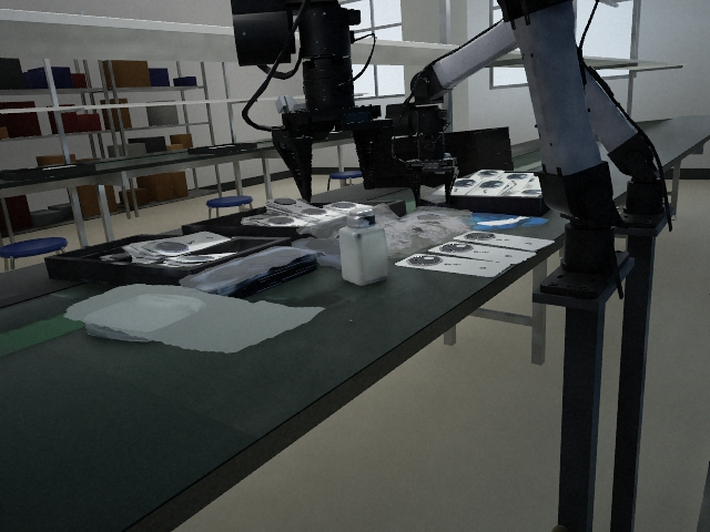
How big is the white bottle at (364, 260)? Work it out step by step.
Physical size ≈ 8.2 cm
Endpoints: (362, 228), (366, 284)
Size in pixels = √((366 - 362)² + (284 - 228)²) = 56 px
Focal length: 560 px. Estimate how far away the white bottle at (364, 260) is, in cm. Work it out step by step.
Depth = focal length · physical size / size in pixels = 560 · 8.2 / 56 = 82.0 cm
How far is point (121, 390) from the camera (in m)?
0.548
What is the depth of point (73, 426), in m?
0.489
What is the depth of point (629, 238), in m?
1.074
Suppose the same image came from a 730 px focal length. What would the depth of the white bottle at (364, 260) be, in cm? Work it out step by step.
Depth = focal length · physical size / size in pixels = 730 · 8.2 / 56 = 106.9 cm
